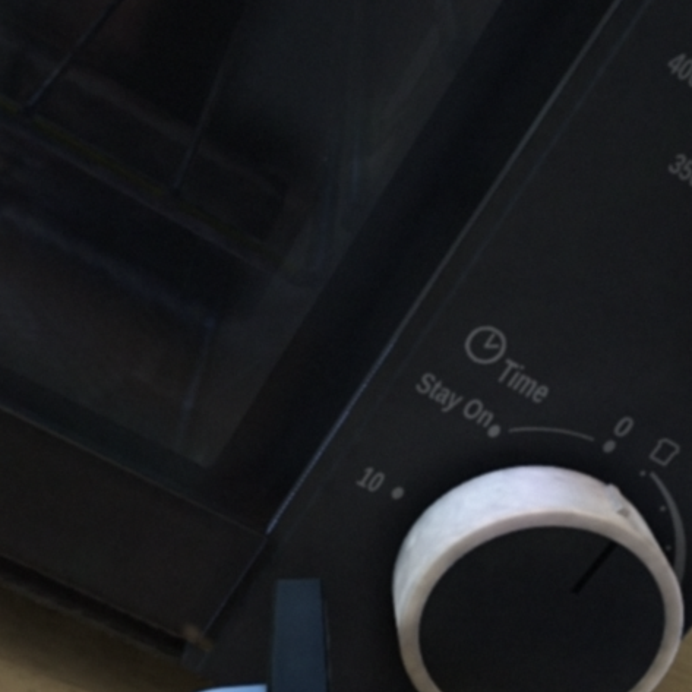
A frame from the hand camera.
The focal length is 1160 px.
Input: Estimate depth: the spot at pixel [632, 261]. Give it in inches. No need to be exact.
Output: 7
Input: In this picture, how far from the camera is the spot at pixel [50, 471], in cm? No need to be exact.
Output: 17
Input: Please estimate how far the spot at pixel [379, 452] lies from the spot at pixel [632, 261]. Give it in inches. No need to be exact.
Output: 2
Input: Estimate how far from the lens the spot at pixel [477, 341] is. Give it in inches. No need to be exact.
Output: 7
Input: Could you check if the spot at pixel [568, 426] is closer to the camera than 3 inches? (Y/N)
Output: N
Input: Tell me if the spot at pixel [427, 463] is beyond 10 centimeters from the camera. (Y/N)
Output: Y
